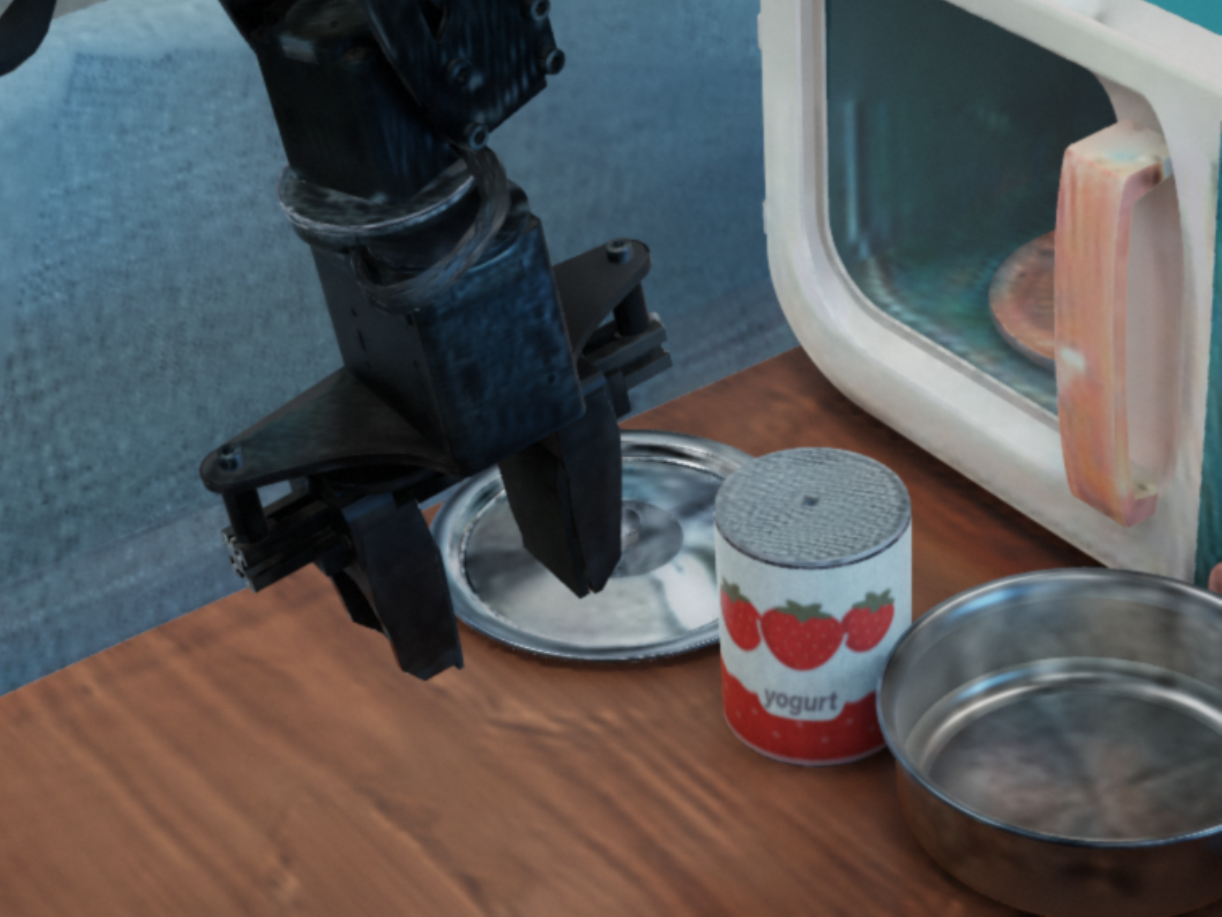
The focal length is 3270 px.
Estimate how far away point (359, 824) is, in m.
0.76
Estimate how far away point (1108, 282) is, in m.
0.74
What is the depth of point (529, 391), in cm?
61.1
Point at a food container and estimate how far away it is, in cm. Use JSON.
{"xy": [779, 560], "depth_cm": 73.2}
